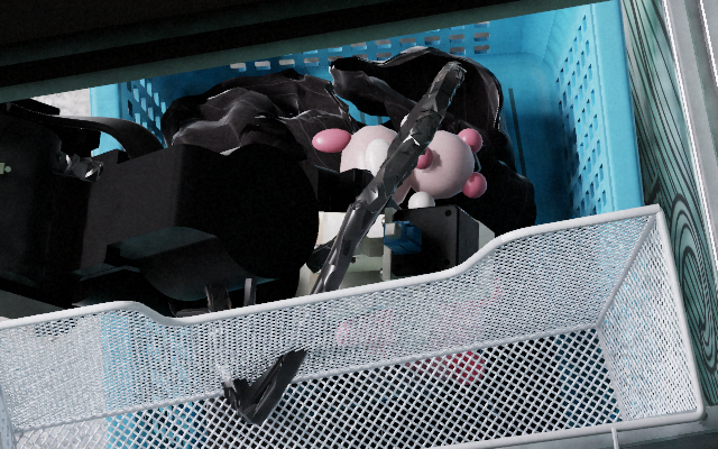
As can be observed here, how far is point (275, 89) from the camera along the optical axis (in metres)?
1.449

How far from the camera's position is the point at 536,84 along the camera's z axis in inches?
59.01

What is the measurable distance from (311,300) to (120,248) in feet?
0.431

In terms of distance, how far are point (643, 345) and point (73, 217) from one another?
25.4cm

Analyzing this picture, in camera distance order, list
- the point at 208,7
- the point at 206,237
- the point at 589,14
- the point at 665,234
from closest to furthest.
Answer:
the point at 208,7 → the point at 665,234 → the point at 206,237 → the point at 589,14

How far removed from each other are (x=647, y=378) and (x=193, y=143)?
369 mm

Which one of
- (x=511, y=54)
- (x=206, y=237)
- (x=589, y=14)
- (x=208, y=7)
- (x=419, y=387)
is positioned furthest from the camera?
(x=511, y=54)

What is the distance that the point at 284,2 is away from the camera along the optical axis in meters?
0.499

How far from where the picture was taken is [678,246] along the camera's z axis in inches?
58.13

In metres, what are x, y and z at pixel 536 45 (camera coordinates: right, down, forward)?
(0.093, -0.094, 1.486)

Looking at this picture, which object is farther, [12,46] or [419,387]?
[419,387]

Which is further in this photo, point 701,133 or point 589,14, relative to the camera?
point 589,14

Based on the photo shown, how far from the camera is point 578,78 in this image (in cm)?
143.6

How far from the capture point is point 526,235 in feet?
3.400

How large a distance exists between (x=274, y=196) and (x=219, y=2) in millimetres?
673

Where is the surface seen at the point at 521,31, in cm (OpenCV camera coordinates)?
(8.4, -10.0, 147.8)

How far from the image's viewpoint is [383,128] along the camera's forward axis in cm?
136.9

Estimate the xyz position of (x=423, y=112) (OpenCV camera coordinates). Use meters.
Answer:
(0.026, -0.045, 1.141)

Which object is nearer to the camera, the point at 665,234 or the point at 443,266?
the point at 665,234

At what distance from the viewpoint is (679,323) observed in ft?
3.354

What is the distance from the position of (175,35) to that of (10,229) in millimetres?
672

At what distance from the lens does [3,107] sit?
3.905 feet

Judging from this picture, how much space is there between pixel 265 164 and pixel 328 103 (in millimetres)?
265
